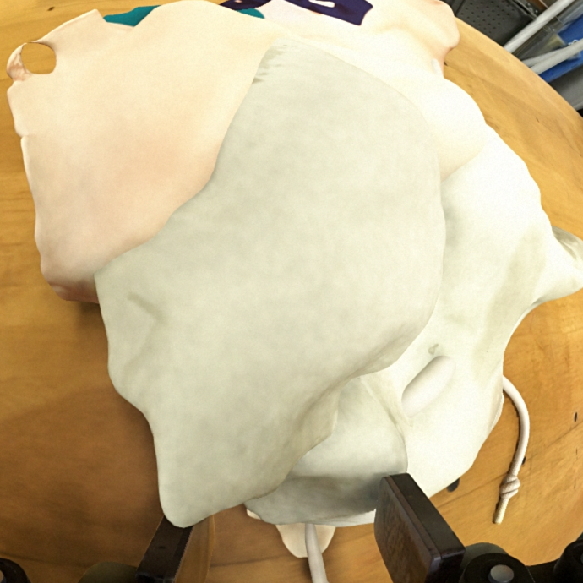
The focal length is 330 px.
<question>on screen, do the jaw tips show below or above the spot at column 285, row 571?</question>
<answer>above</answer>
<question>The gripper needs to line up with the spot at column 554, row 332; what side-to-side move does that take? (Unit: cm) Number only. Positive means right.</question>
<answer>19.6</answer>
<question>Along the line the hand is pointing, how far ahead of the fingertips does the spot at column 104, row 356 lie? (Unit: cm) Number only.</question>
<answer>2.7</answer>
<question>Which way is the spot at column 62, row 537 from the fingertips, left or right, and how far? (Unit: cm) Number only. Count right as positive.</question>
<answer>-8.4</answer>
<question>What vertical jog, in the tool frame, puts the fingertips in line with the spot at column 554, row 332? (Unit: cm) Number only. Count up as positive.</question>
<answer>3.0</answer>
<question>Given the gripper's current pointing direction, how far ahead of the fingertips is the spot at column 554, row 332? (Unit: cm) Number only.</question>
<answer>9.1</answer>
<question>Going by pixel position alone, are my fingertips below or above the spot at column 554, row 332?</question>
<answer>below</answer>
